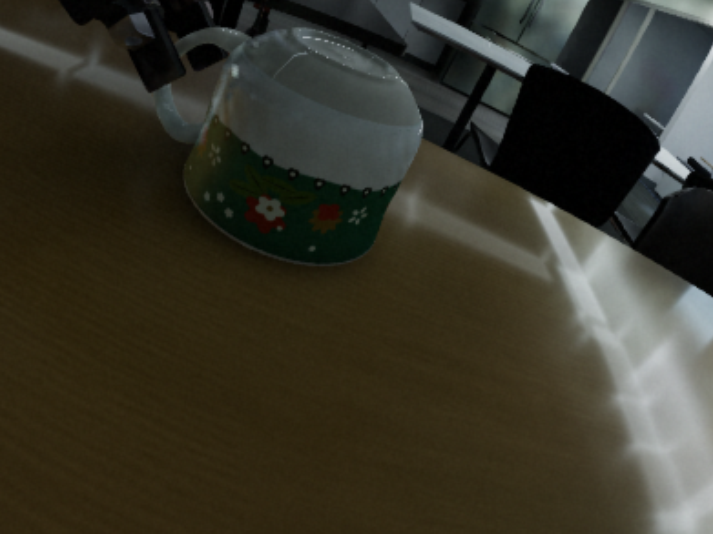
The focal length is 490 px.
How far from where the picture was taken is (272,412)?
16.7 cm

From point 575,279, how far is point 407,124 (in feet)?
0.757

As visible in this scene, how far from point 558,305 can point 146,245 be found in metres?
0.268

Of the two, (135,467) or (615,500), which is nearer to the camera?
(135,467)

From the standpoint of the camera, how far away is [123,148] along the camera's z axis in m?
0.243

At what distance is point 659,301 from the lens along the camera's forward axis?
0.429 m

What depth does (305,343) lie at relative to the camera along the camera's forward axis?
0.200 m

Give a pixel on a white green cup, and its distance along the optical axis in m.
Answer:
(351, 139), 0.200 m

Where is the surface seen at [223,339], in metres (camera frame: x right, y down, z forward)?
(-0.051, 0.029, 0.182)

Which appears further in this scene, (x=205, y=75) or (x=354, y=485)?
(x=205, y=75)

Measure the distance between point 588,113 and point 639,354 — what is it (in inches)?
38.24

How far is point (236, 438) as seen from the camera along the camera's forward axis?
0.501 feet

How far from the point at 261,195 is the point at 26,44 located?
0.257m

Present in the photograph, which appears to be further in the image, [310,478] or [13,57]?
[13,57]

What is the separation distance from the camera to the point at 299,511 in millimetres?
142

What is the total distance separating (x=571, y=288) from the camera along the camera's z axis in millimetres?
354

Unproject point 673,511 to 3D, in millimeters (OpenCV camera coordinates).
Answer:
(175, 139, 207)

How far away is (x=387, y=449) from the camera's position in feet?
0.578
